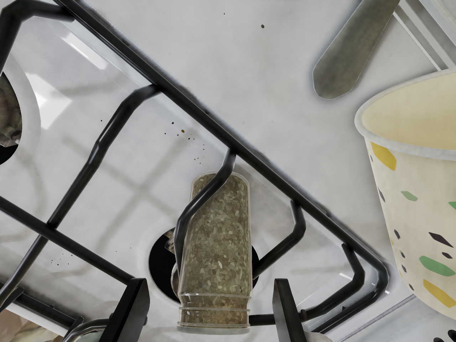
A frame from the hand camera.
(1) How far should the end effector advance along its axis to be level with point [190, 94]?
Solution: 43 mm
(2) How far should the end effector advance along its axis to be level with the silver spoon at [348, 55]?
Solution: 33 mm
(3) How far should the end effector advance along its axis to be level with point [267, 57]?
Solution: 40 mm
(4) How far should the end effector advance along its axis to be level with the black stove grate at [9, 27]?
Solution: 15 mm
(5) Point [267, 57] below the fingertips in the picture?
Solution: no
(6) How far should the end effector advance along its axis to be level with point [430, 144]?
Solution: 34 mm
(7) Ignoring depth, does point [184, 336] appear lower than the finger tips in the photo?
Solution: yes
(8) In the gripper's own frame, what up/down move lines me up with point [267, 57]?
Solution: up: 117 mm
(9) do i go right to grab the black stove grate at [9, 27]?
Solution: no
